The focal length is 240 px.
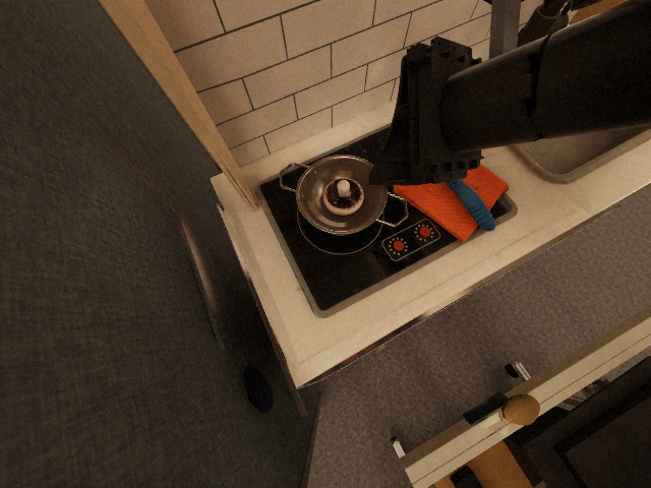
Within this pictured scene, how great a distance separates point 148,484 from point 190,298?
184mm

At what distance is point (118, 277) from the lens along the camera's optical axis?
204mm

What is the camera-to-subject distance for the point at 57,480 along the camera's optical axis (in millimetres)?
109

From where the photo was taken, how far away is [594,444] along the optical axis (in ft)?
0.69

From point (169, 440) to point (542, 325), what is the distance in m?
1.11

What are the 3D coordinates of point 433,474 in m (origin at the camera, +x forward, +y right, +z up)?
(0.218, 0.097, -0.206)

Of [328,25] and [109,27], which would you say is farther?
[109,27]

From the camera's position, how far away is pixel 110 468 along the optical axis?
13.1 cm

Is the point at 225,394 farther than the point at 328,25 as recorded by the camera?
Yes

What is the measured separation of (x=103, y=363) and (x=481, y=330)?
3.286ft

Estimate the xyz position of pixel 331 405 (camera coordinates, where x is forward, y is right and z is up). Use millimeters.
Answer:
(791, 18, -523)

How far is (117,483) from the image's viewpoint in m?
0.13

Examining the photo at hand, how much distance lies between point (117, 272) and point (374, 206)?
0.25m

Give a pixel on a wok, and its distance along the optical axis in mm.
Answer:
(307, 199), 290 mm

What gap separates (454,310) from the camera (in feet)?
2.87

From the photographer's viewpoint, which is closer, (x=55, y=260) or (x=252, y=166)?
(x=55, y=260)

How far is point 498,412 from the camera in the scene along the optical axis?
0.760 feet

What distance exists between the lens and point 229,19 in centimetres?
19.6
